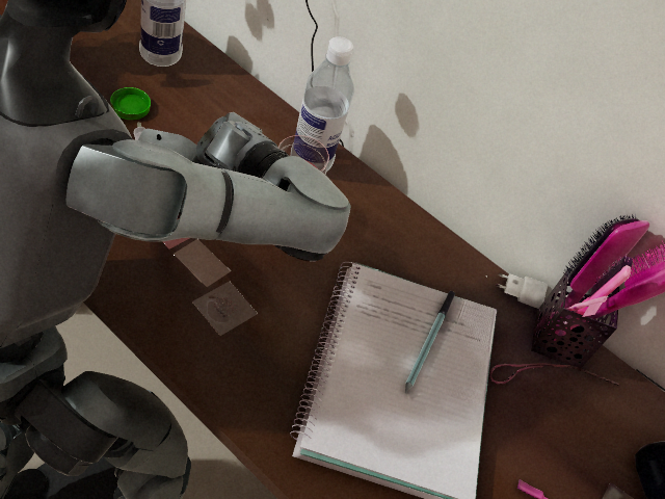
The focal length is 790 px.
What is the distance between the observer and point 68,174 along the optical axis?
0.688 m

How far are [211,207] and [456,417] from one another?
1.402 feet

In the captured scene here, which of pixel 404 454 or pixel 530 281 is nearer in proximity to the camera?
pixel 404 454

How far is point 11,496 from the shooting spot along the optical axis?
58.58 inches

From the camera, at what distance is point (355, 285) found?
1.039 meters

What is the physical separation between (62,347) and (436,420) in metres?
0.455

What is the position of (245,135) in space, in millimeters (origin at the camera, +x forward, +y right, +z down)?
(863, -94, -124)

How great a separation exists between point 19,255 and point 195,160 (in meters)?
0.289

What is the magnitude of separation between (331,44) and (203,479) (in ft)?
3.255

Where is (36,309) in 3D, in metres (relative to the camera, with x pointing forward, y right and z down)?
(0.785, -0.292, 0.059)

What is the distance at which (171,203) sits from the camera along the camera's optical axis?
0.692 meters

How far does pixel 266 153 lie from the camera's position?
0.841 metres

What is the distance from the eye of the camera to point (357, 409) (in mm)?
929

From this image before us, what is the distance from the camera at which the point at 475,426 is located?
37.28 inches

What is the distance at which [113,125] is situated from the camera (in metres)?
0.714

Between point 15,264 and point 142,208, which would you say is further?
point 15,264

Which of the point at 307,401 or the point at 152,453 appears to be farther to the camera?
the point at 152,453
